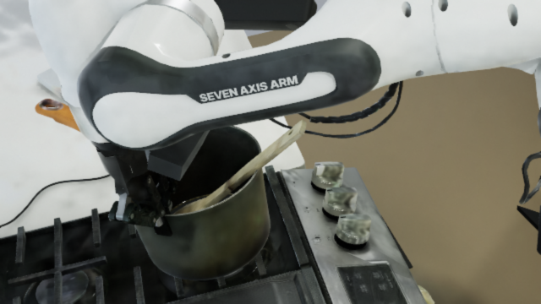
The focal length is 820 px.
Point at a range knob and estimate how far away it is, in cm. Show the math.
Pixel: (345, 198)
Edge pixels: (322, 201), (355, 201)
Apparent span = 355 - 322 = 33 px
Real span ≈ 5.2 cm
Distance from the camera = focal length * real span / apparent span = 820 * 5.2 / 33 = 129.2 cm
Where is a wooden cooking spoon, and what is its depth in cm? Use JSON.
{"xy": [253, 167], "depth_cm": 100.9}
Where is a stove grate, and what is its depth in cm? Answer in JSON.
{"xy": [38, 277], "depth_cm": 123.1}
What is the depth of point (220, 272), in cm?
103.6
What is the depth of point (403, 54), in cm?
66.7
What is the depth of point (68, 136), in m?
1.595
